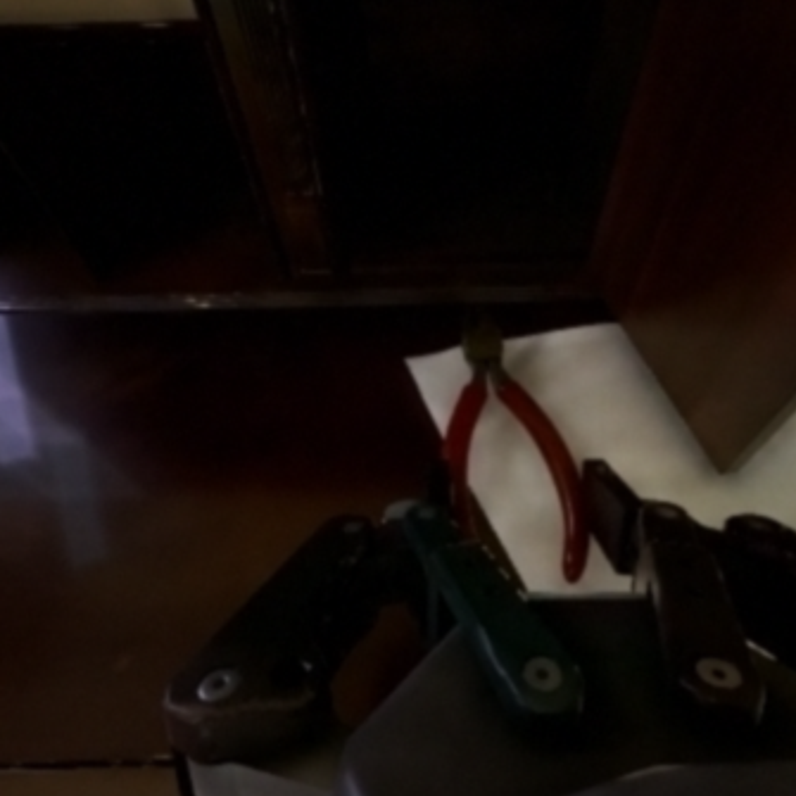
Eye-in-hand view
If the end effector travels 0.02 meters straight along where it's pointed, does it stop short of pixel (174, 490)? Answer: Yes
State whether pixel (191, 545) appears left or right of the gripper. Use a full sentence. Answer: To grasp pixel (191, 545), the jaws have to slide left.
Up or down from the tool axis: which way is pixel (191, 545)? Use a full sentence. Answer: In the end effector's frame, the vertical direction toward pixel (191, 545) is down.
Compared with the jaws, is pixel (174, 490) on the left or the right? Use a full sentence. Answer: To center on pixel (174, 490), the arm must translate left.
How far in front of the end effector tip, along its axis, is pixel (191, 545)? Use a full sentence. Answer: The approach-axis offset between the TCP and pixel (191, 545) is 0.015 meters.
